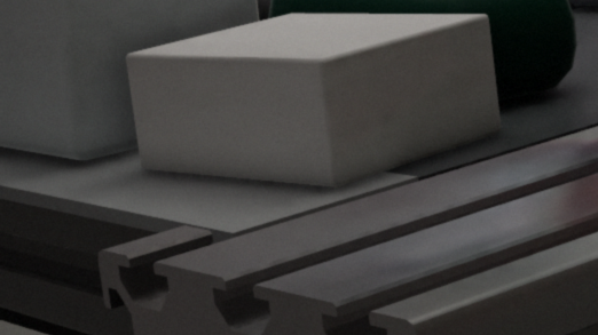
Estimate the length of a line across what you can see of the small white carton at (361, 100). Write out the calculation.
Real span ~ 7.6 cm
Edges: (132, 100), (498, 100)
Span in pixels = 498 - 132 = 366 px
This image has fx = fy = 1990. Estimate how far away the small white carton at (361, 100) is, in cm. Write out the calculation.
Distance from the camera = focal length * real span / span in pixels = 1990 * 7.6 / 366 = 41.3 cm
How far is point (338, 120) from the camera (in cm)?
37.8
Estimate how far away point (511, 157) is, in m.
0.388
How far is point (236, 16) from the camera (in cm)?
45.6
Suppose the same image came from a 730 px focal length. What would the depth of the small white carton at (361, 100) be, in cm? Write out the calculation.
Distance from the camera = focal length * real span / span in pixels = 730 * 7.6 / 366 = 15.2 cm
